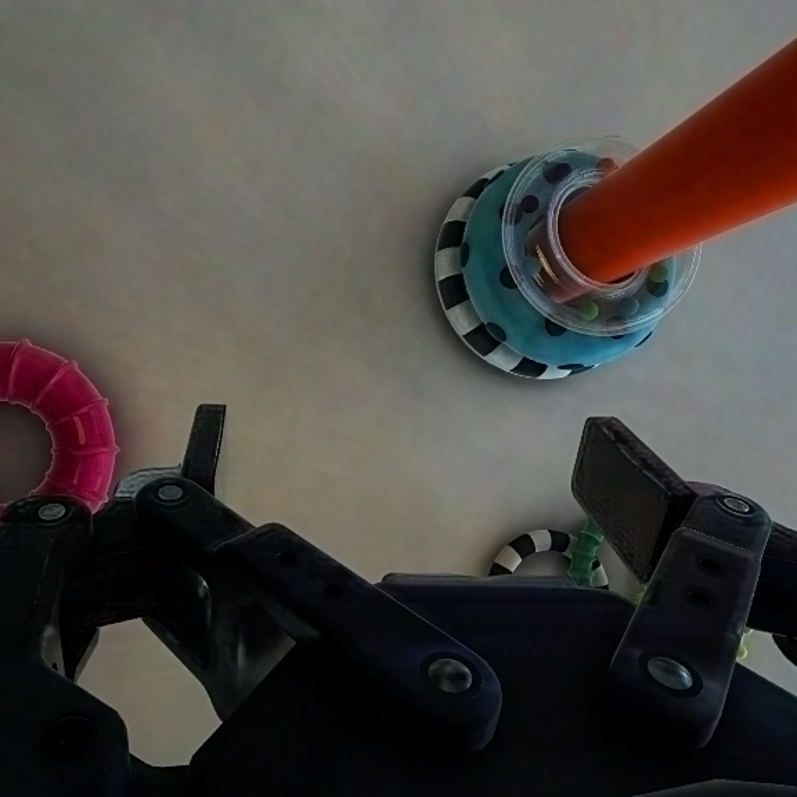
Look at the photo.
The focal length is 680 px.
What is the pink ring @ (80, 460)'s position relative to the fingertips, in the tool frame? Roughly is fine. Tell me briefly.
0.11m to the left, 0.06m down and 0.09m forward to get there.
Which is the shorter reach from the fingertips, point (431, 233) or the clear transparent ring @ (602, 302)? Tell me briefly.
It would be the clear transparent ring @ (602, 302).
